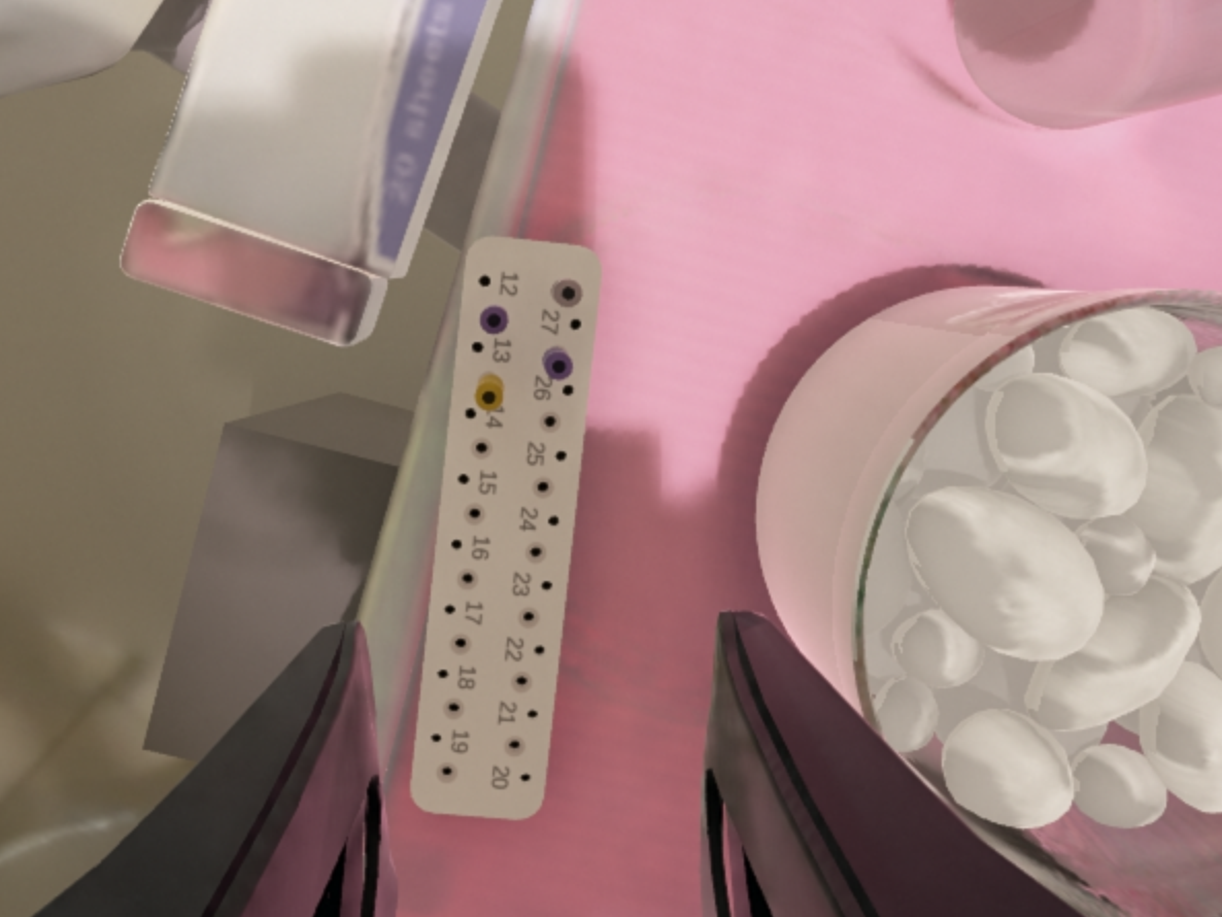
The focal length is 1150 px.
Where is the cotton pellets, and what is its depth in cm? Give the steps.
Position in the image: (1043, 571)
Edge pixels: (921, 496), (1085, 640)
Apparent span = √((1085 − 921)² + (640 − 496)²) = 218 px
True span ≈ 2.5 cm
Depth = focal length × true span / apparent span = 1150 × 2.5 / 218 = 13.2 cm
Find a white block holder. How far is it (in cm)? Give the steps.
Position in the image: (497, 549)
Edge pixels: (476, 815), (536, 241)
Apparent span = √((536 − 476)² + (815 − 241)²) = 577 px
True span ≈ 8.0 cm
Depth = focal length × true span / apparent span = 1150 × 8.0 / 577 = 15.9 cm
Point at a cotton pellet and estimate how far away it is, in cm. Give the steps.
Position in the image: (1152, 336)
Edge pixels: (1059, 365), (1194, 342)
Apparent span = √((1194 − 1059)² + (365 − 342)²) = 137 px
True span ≈ 1.7 cm
Depth = focal length × true span / apparent span = 1150 × 1.7 / 137 = 14.3 cm
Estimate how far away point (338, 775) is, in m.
0.077
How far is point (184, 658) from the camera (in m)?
0.843
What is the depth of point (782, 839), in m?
0.065
